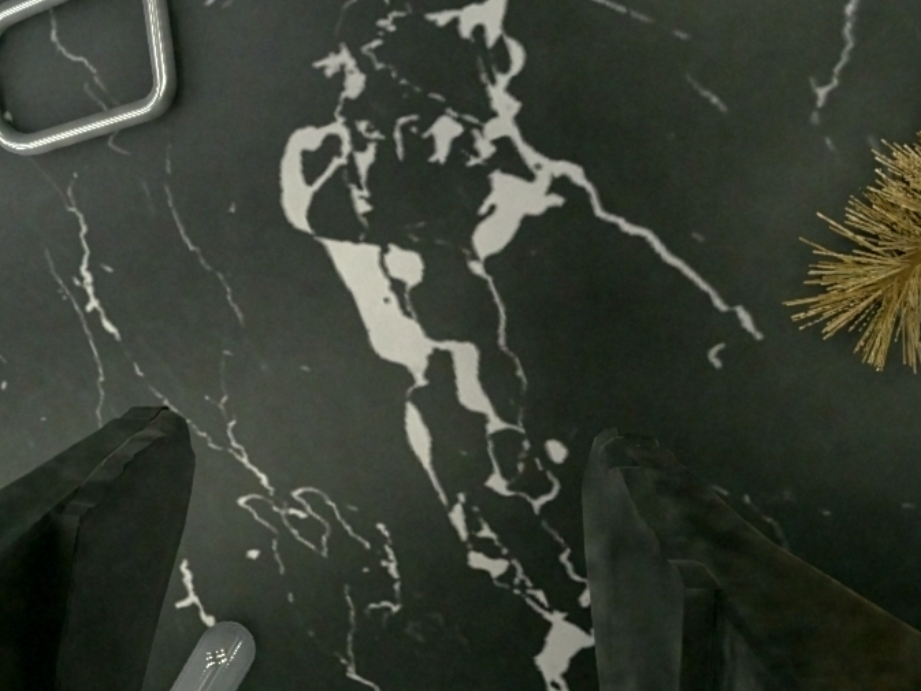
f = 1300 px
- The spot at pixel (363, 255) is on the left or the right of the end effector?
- left
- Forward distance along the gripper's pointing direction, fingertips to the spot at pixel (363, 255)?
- 3.0 inches
